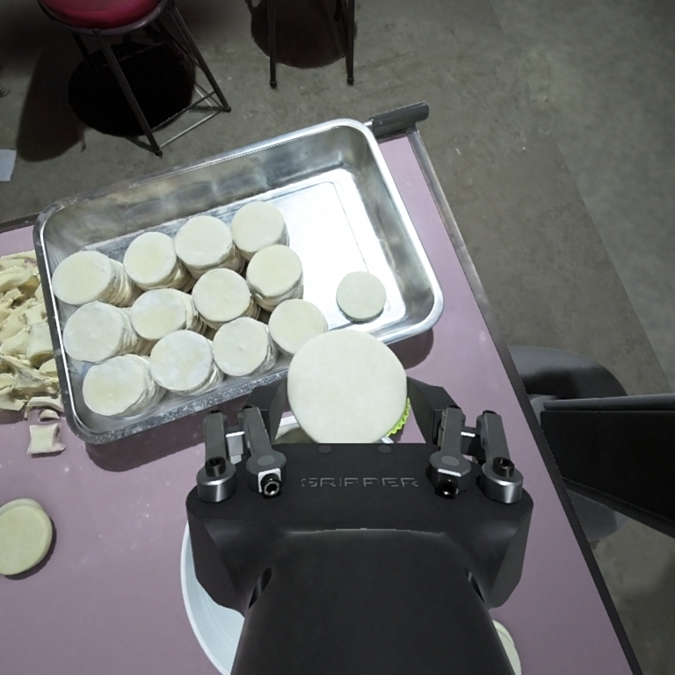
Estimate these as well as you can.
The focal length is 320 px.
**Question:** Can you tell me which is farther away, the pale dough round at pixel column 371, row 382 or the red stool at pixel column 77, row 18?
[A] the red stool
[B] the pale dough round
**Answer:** [A] the red stool

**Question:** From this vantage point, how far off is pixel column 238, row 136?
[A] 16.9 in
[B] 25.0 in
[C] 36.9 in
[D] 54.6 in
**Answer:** [D] 54.6 in

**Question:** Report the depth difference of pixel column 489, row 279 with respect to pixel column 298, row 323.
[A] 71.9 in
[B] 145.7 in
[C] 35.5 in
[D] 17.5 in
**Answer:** [C] 35.5 in

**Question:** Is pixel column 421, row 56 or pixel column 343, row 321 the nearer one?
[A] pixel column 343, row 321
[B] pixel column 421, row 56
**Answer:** [A] pixel column 343, row 321

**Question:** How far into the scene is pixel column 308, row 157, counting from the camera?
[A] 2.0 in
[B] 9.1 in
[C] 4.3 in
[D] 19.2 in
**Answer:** [D] 19.2 in

